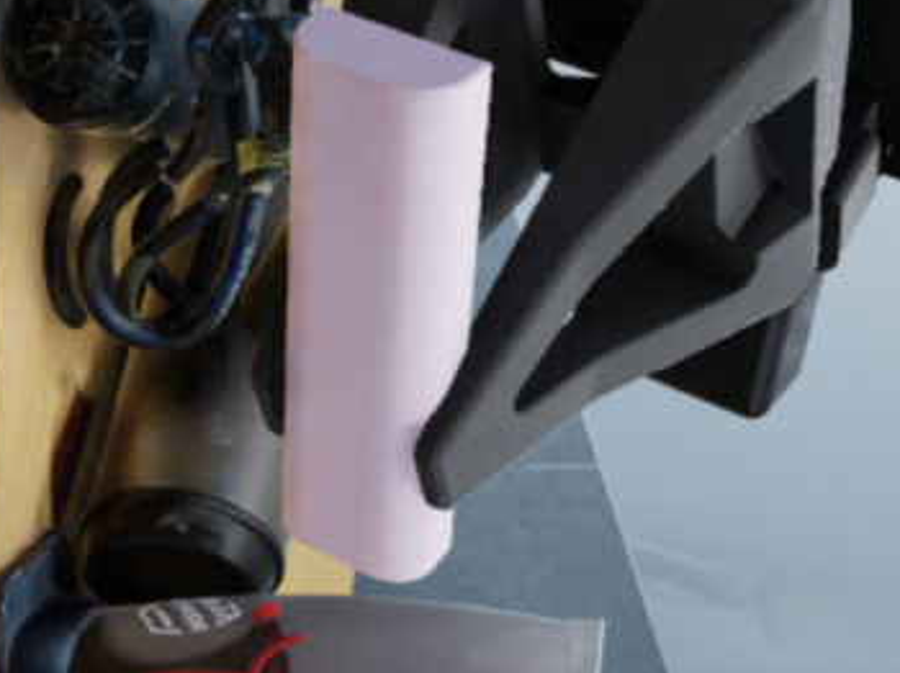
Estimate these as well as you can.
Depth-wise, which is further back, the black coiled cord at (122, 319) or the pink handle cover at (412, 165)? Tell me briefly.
The black coiled cord, I'd say.
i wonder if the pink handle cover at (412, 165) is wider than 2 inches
No.
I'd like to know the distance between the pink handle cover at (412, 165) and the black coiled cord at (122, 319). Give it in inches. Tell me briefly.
Around 13.0 inches, point to point.
